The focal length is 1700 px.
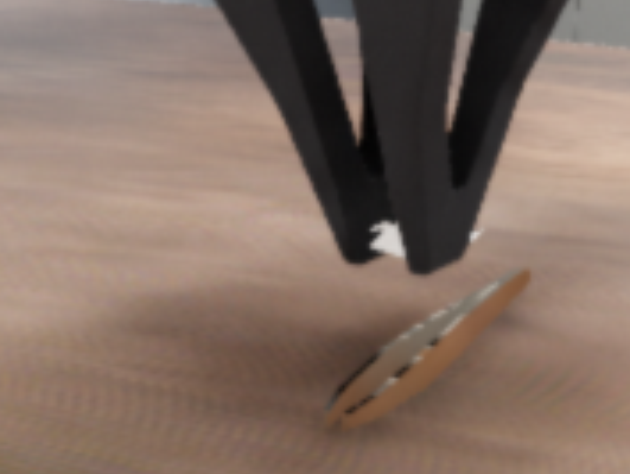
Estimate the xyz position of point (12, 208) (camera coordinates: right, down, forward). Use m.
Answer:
(-0.071, -0.007, 0.402)

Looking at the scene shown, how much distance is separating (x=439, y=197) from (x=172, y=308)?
0.209ft

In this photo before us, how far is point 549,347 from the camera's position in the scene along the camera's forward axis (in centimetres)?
30.5

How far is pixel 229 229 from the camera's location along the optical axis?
0.383m

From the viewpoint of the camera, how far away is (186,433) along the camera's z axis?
0.267m

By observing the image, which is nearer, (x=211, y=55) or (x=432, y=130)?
(x=432, y=130)

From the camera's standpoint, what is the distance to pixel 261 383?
0.944 ft

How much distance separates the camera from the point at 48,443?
0.863ft

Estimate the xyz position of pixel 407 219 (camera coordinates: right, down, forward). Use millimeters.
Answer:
(16, -3, 291)

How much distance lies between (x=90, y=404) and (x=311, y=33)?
2.81 inches

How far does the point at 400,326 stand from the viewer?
1.039 feet

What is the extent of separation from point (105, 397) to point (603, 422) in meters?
0.081

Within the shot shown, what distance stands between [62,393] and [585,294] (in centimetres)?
10.9

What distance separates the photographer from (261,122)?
49.8 centimetres

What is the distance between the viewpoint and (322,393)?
28.3 cm

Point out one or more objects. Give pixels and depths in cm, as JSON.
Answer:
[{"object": "tweezers", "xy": [428, 343], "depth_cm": 29.8}]
